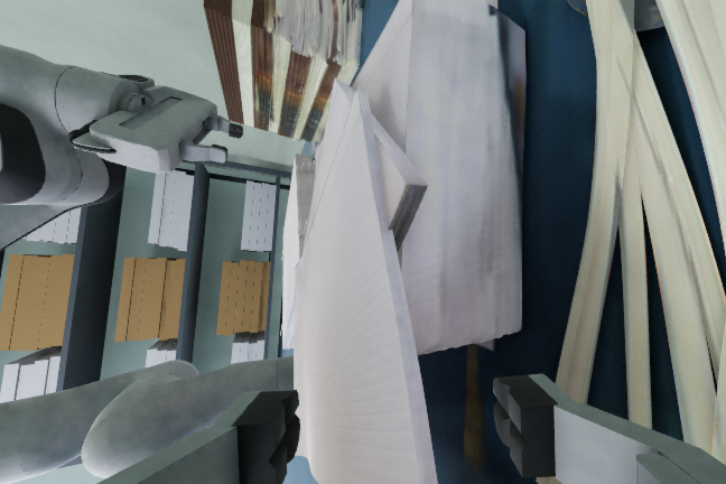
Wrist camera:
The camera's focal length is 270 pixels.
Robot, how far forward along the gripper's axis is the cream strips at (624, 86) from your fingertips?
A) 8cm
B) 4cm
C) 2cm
A
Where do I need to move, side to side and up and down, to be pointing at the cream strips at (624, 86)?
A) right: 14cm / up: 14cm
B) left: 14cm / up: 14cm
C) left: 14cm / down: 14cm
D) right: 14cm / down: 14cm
A
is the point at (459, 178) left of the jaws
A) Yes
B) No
B
